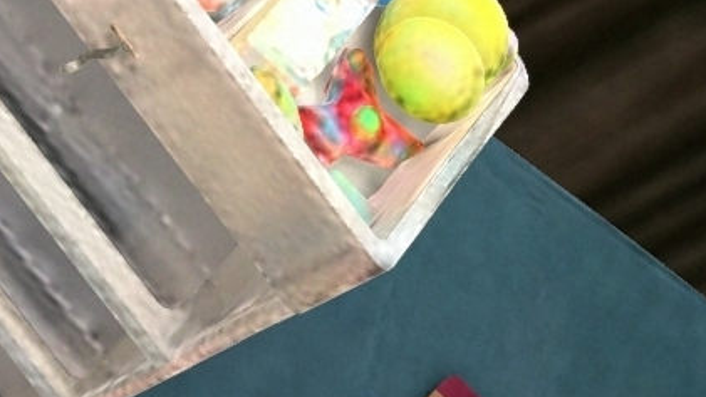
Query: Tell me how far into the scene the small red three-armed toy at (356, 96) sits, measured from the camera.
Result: 32.1 inches
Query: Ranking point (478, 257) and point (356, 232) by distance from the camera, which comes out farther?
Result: point (478, 257)
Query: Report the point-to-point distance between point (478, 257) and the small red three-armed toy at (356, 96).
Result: 13.3 inches
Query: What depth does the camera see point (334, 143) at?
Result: 31.7 inches
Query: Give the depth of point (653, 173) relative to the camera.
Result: 63.4 inches
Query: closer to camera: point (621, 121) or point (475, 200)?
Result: point (475, 200)
